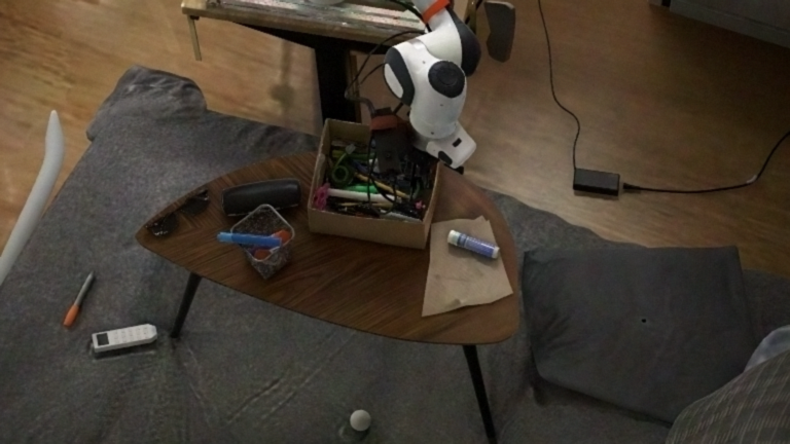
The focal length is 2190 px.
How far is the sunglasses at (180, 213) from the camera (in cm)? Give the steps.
Real size ≈ 13.0 cm
Opposite edges: (152, 232), (207, 196)
Size in pixels = √((207 - 152)² + (232 - 196)²) = 66 px
Distance from the camera = focal length × real size / size in pixels = 2190 × 13.0 / 66 = 431.4 cm
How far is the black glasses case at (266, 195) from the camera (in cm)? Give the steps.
Real size ≈ 15.8 cm
Opposite edges: (221, 202), (301, 190)
Size in pixels = √((301 - 221)² + (202 - 190)²) = 81 px
Distance from the camera = focal length × real size / size in pixels = 2190 × 15.8 / 81 = 427.2 cm
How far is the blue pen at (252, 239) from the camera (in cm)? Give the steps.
Real size ≈ 9.4 cm
Opposite edges: (231, 237), (280, 242)
Size in pixels = √((280 - 231)² + (242 - 237)²) = 49 px
Distance from the camera = focal length × real size / size in pixels = 2190 × 9.4 / 49 = 420.1 cm
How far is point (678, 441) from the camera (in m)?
4.297
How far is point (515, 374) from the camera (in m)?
4.633
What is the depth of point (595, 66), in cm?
555.8
